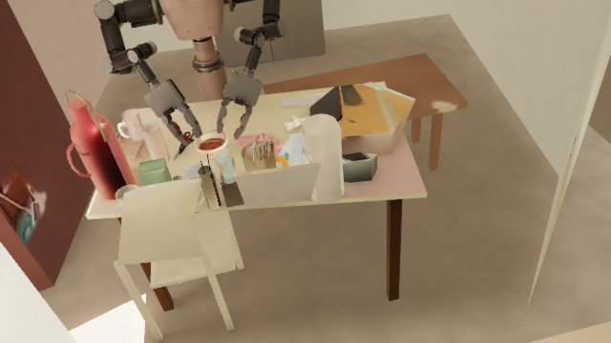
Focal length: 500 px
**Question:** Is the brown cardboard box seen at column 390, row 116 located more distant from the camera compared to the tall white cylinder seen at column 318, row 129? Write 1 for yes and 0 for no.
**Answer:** 1

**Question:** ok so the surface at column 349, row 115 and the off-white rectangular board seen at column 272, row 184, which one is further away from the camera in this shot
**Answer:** surface at column 349, row 115

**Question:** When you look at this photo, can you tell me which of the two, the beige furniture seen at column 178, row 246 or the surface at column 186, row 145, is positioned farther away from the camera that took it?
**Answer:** surface at column 186, row 145

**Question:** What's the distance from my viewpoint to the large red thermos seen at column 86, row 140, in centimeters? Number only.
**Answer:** 184

